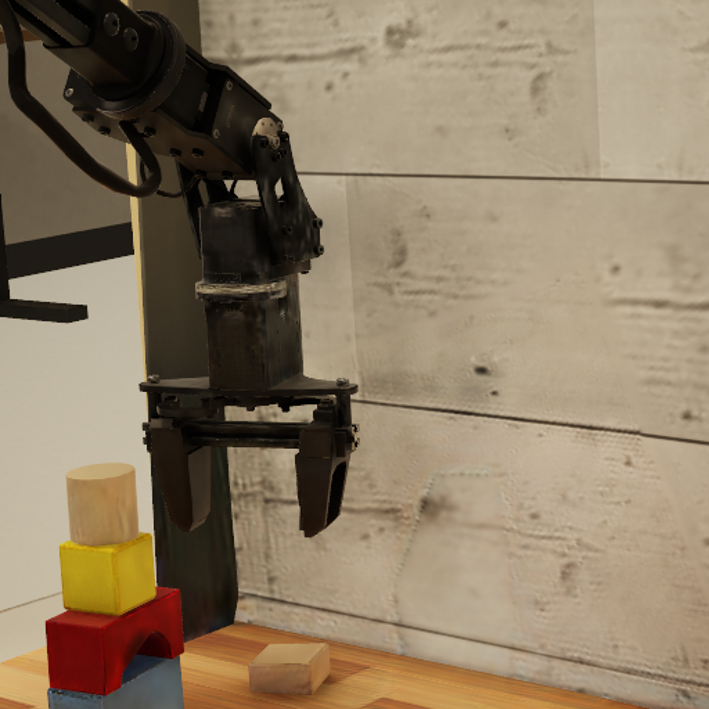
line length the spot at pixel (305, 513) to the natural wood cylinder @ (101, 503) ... 93 mm
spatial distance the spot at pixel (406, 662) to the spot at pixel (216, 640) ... 104 mm
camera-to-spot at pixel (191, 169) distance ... 934 mm
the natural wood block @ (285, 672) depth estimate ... 964 mm
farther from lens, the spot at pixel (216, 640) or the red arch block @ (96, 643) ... the spot at pixel (216, 640)
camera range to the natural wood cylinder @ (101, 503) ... 896 mm
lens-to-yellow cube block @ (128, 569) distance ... 902 mm
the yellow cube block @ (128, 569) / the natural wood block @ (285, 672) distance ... 103 mm
